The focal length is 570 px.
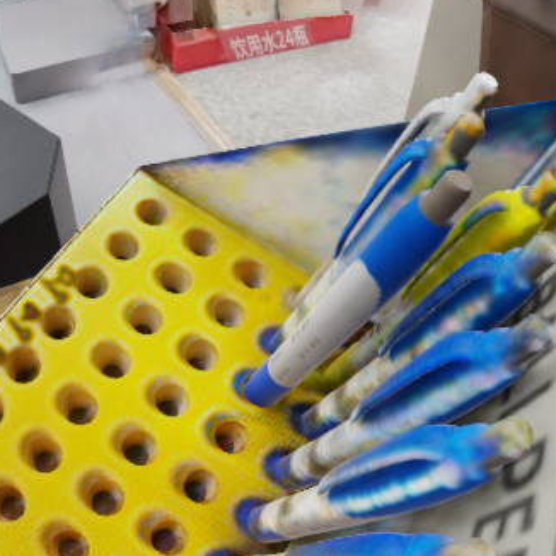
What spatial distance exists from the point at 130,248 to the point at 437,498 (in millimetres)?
130

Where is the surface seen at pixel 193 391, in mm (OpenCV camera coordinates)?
(-22, 31, 153)

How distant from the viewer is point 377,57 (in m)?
1.249

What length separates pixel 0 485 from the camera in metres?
0.124

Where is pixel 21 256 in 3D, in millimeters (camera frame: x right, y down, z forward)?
(-238, -16, 496)

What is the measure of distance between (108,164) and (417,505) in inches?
35.26

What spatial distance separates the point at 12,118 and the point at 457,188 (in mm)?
586

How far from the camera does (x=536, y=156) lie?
0.120m

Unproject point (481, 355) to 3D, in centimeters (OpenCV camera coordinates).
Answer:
(2.8, 1.1, 7.7)

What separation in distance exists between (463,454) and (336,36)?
4.407 feet

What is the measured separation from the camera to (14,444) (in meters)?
0.130

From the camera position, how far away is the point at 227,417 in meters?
0.152

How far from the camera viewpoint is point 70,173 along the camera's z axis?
87.1 centimetres

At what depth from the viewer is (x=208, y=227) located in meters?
0.181

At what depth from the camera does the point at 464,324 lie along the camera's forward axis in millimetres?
95

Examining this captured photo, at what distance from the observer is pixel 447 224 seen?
8.5 cm
